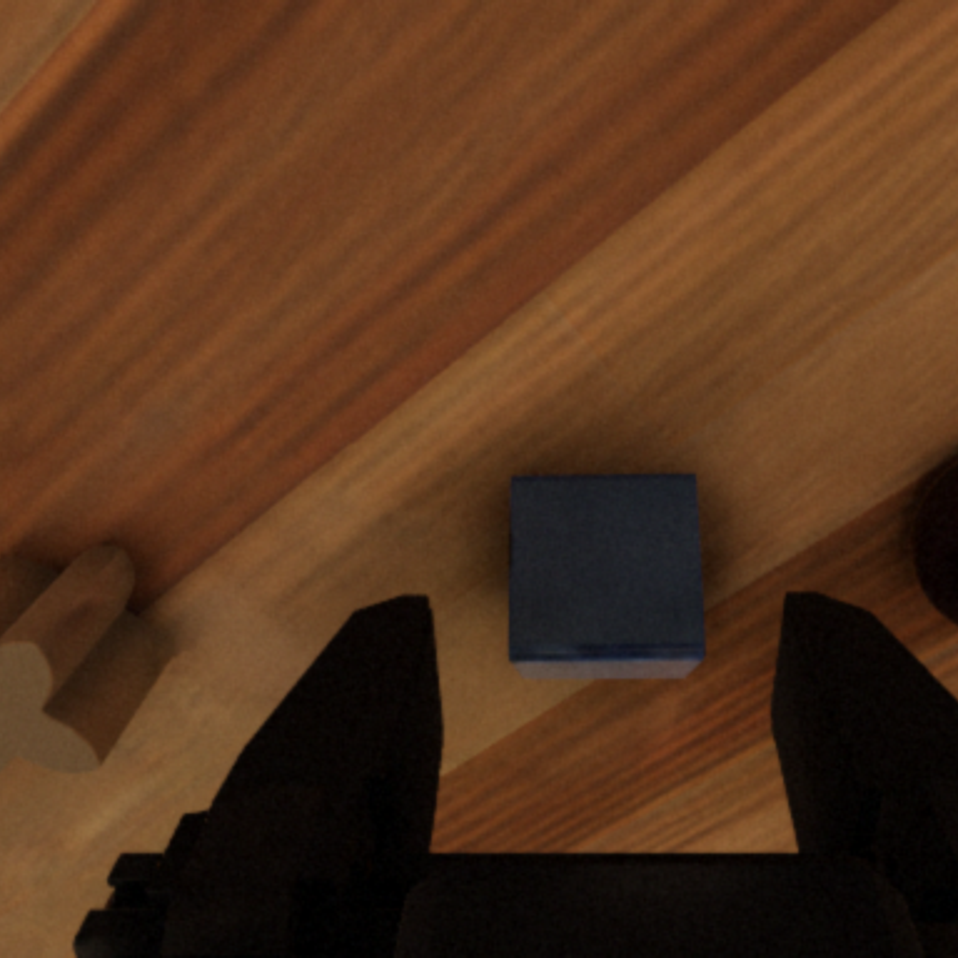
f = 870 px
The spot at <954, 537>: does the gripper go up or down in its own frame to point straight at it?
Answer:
Up.
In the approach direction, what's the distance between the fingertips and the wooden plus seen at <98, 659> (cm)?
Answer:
1.1 cm.
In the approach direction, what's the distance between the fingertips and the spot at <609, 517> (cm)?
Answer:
1.7 cm.
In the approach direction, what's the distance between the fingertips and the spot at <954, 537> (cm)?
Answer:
1.1 cm.
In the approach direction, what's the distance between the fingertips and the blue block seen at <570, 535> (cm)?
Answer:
1.5 cm.
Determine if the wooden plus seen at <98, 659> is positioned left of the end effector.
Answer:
Yes.
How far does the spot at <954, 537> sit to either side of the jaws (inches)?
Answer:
Right: 2.0 in.
